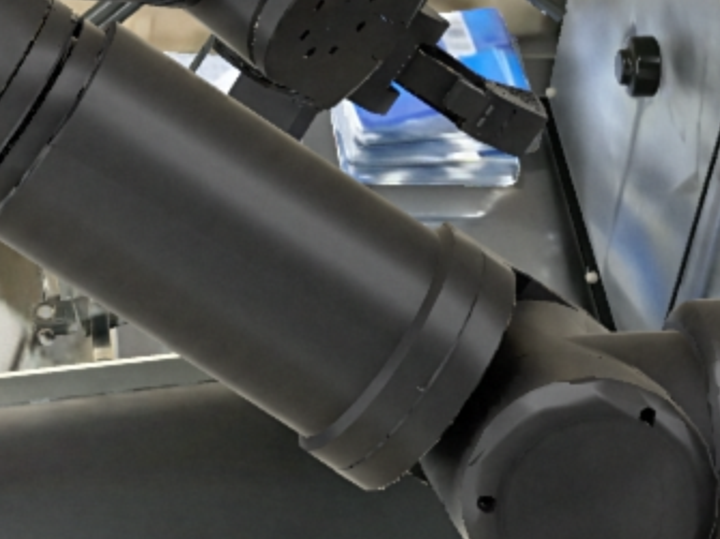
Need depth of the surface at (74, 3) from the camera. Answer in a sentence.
The z-distance from the camera to the surface at (74, 3) is 1.91 m.
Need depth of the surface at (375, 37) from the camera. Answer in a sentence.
The z-distance from the camera to the surface at (375, 37) is 1.27 m.
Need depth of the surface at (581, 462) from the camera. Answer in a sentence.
The z-distance from the camera to the surface at (581, 462) is 1.01 m.
